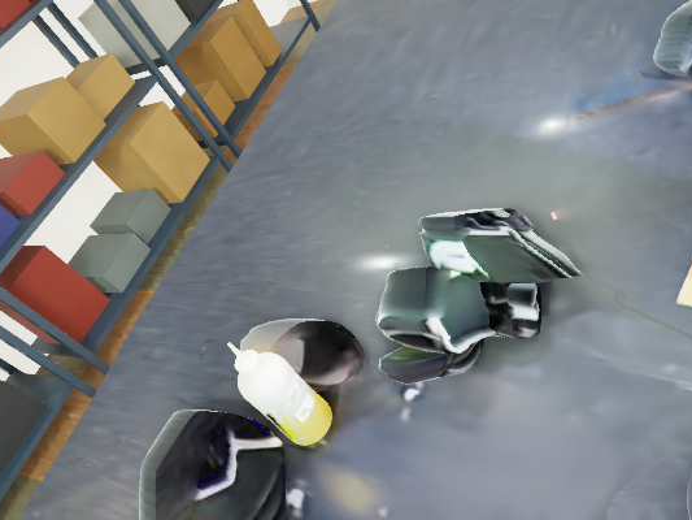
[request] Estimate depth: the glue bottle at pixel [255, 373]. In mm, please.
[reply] 669
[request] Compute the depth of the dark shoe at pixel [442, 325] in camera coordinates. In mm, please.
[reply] 686
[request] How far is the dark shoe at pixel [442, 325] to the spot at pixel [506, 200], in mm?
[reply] 275
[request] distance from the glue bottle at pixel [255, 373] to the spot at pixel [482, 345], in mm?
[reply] 278
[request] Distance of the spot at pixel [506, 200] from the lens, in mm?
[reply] 865
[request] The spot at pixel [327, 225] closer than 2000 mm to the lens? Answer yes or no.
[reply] Yes
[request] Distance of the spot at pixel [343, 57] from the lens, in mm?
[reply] 1416
